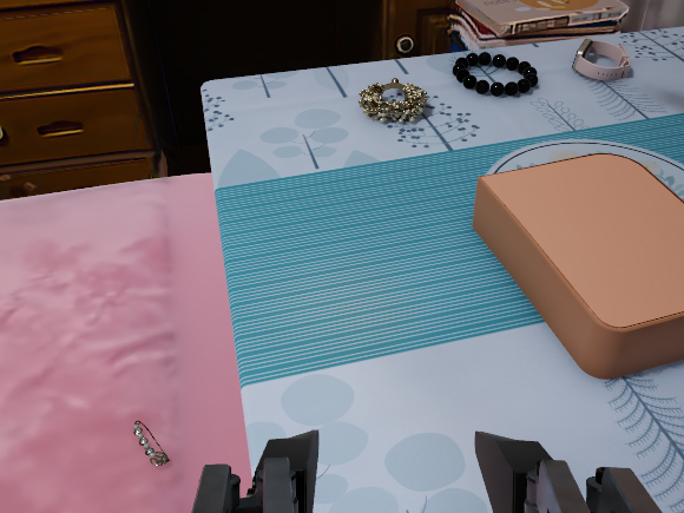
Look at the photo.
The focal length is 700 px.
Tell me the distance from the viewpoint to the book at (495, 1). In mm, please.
1231 millimeters
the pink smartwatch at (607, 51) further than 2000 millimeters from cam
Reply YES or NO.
NO
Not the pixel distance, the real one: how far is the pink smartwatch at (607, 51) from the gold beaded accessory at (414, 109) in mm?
270 millimeters
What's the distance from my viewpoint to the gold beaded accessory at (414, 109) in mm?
711 millimeters
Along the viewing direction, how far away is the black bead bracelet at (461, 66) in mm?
783 millimeters
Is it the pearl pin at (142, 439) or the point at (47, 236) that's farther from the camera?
The point at (47, 236)
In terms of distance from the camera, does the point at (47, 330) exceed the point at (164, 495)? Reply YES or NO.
YES
